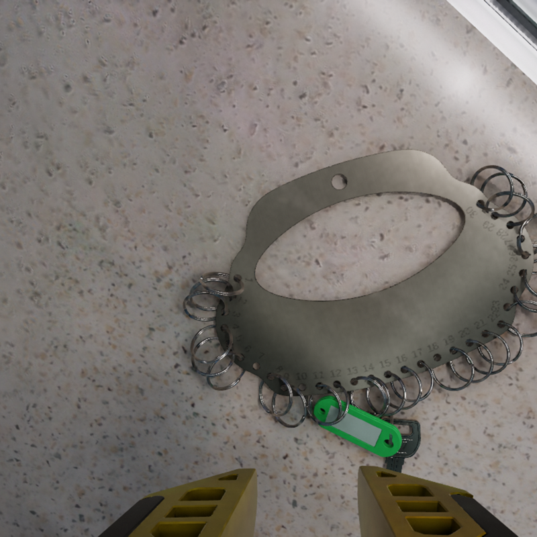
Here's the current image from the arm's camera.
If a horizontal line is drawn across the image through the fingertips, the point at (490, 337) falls above it.
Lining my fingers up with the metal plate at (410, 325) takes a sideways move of 5 cm to the right.
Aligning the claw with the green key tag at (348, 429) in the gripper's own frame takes 2 cm to the right and 4 cm down.
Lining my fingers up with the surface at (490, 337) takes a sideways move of 10 cm to the right.
